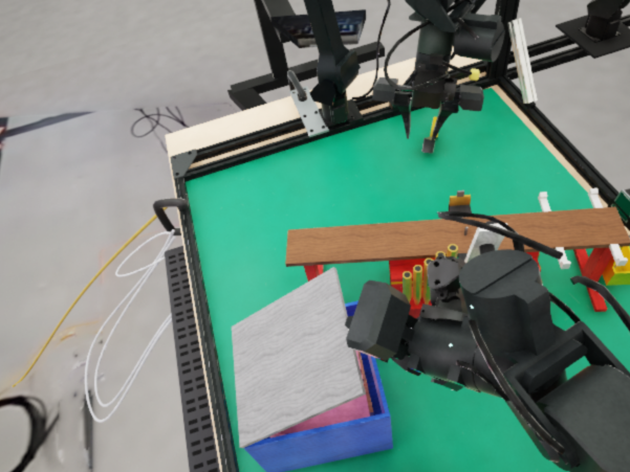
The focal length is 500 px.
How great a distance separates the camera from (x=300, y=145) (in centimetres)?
109.6

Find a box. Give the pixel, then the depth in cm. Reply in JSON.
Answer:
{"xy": [309, 338], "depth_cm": 58.4}

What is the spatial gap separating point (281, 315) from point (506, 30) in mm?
785

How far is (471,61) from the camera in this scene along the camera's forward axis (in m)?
1.20

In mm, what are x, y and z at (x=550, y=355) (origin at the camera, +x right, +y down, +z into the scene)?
(172, 87, 365)

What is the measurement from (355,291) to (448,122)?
455 millimetres

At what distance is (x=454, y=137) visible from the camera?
1042 millimetres

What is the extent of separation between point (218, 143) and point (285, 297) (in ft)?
1.92

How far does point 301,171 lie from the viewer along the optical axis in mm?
1048

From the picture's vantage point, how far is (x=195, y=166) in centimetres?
108.1

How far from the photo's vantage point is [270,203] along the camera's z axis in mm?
1005

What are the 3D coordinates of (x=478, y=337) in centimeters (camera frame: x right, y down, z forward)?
(11.5, 7.2, 35.2)

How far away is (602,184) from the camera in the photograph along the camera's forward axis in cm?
89.4

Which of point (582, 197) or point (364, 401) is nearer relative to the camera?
point (364, 401)

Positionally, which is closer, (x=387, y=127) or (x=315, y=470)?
(x=315, y=470)

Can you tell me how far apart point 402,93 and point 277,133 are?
351 millimetres

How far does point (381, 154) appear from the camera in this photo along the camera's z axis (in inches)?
41.08

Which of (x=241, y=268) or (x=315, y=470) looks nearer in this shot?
(x=315, y=470)
